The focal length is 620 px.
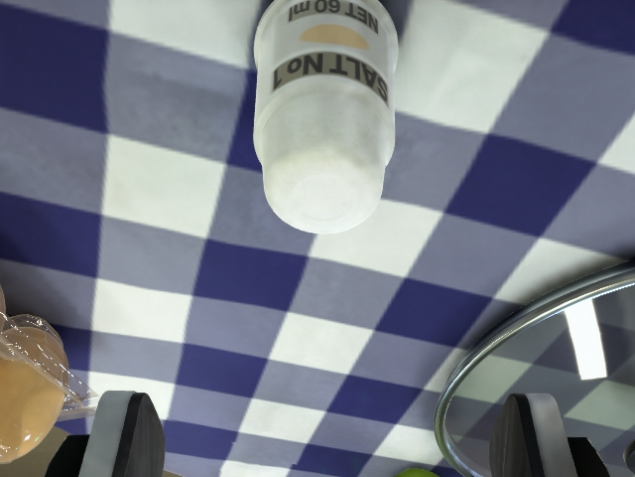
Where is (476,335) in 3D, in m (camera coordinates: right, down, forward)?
(0.077, 0.047, 0.301)

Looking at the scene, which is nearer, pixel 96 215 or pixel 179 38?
pixel 179 38

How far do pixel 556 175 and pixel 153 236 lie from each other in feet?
0.527

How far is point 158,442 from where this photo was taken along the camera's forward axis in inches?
4.33

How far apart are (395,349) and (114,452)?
0.752 ft

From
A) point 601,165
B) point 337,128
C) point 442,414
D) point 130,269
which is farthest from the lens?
point 442,414

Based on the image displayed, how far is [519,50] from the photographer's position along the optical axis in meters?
0.196

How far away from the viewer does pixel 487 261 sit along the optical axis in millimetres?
264

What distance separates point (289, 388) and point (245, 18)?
0.209 metres

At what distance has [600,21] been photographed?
0.619 feet

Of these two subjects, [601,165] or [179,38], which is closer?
[179,38]

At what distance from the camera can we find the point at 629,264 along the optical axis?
0.260m

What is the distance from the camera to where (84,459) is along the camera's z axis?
9.2cm

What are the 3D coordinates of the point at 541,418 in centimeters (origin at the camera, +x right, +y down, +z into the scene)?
(3.5, 2.8, 9.7)

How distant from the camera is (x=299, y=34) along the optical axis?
166mm

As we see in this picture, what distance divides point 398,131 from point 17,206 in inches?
6.01

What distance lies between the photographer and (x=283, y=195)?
14.6cm
